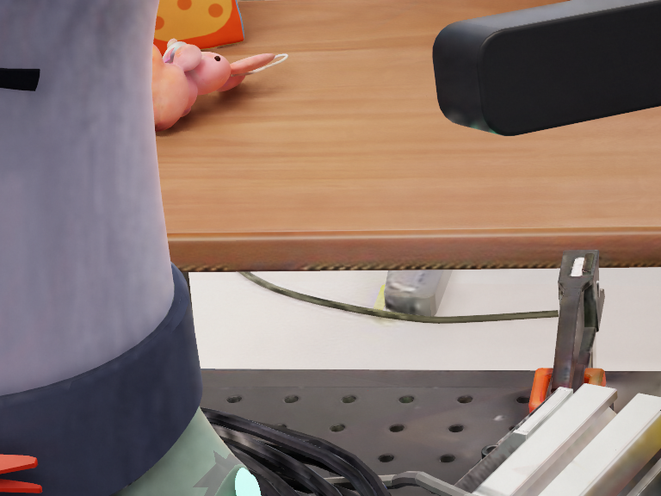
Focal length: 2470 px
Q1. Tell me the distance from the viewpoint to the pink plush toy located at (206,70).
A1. 1.28 metres

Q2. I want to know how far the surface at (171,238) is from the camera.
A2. 1.16 metres

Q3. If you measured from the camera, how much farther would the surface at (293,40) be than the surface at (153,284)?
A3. 0.68 metres

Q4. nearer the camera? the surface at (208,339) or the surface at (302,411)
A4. The surface at (302,411)

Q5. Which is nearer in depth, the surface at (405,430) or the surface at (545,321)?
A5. The surface at (405,430)

